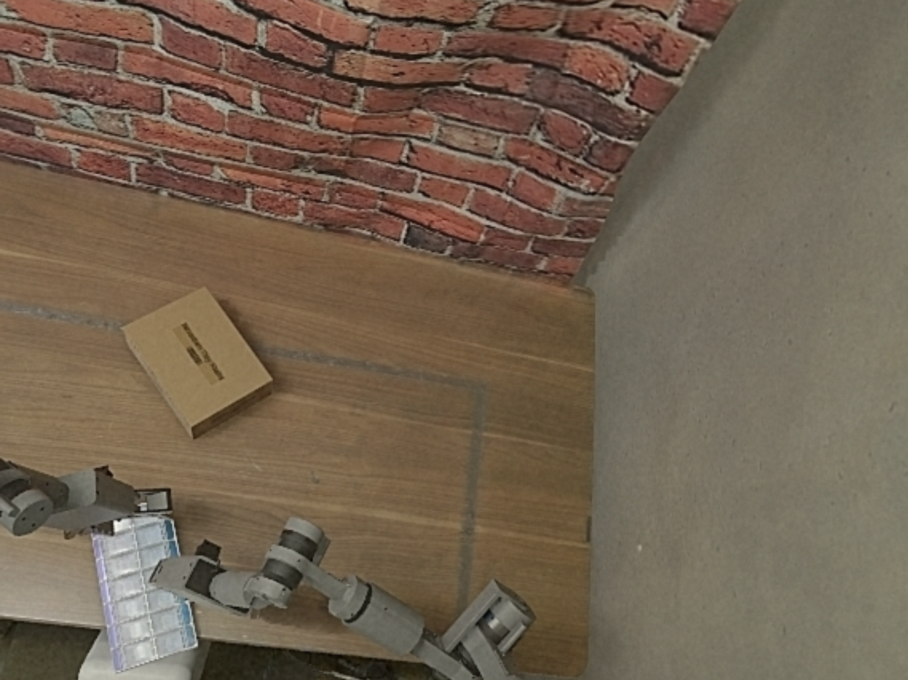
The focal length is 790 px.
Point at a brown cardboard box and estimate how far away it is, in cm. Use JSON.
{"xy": [213, 353], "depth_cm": 129.4}
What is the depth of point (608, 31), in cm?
113.2
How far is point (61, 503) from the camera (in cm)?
94.1
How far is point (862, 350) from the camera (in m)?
0.844
